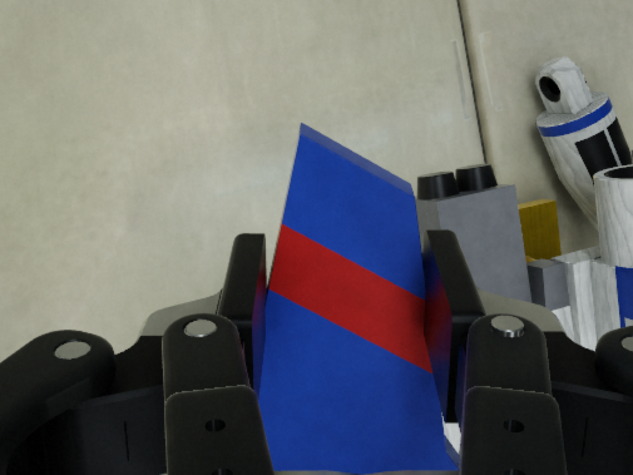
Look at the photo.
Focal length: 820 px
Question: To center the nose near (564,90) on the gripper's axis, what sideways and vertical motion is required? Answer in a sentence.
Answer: Go 110 mm to the right and 16 mm down.

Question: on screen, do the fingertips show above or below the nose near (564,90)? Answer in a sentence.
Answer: The fingertips appear below the nose near (564,90) in the picture.

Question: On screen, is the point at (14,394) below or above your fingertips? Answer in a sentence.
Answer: The point at (14,394) appears below the fingertips in the picture.

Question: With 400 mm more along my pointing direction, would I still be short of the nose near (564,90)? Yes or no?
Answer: no

